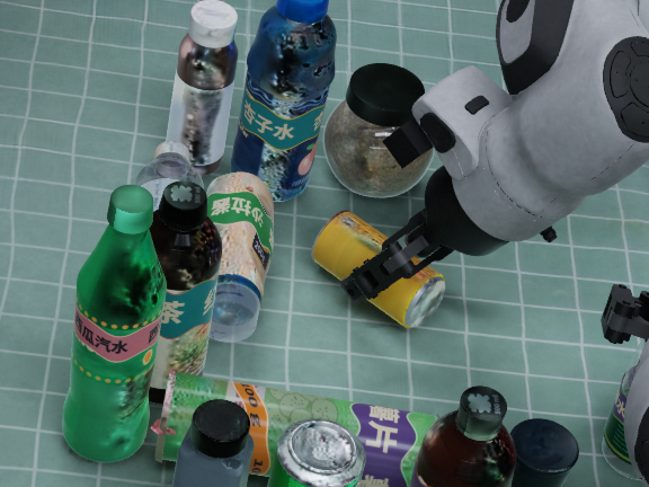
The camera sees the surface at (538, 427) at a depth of 142 cm.
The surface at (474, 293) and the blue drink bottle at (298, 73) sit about 23 cm from each other.
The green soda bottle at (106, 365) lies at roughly 143 cm from the camera.
